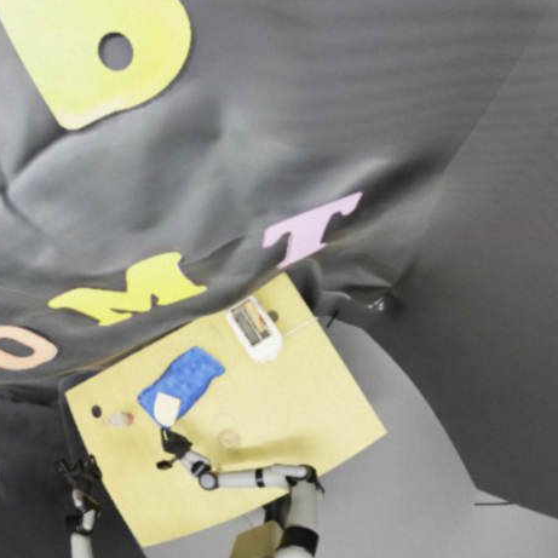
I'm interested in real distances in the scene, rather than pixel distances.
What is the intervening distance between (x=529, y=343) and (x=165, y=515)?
150.6 cm

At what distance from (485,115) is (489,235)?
1.394ft

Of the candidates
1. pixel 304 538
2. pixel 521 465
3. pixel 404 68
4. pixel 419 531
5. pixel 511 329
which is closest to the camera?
pixel 404 68

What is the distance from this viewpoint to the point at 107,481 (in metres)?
0.874

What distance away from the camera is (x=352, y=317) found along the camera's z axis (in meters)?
1.684

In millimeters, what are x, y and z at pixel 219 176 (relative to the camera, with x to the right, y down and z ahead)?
(-104, -181, 481)

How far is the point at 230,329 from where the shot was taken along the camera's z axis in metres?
1.126

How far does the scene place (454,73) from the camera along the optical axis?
0.878ft

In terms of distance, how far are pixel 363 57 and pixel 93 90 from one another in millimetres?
314

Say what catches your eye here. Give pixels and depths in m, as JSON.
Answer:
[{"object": "blue towel", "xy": [201, 366], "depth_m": 1.048}]

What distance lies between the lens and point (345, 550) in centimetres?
128.9

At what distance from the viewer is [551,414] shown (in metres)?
0.663

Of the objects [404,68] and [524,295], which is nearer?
[404,68]

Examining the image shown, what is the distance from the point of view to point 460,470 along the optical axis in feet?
4.787

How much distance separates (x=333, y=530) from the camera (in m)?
1.354

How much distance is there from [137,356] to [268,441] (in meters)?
0.631

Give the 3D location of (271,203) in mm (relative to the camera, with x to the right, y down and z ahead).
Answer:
(-14, -147, 555)
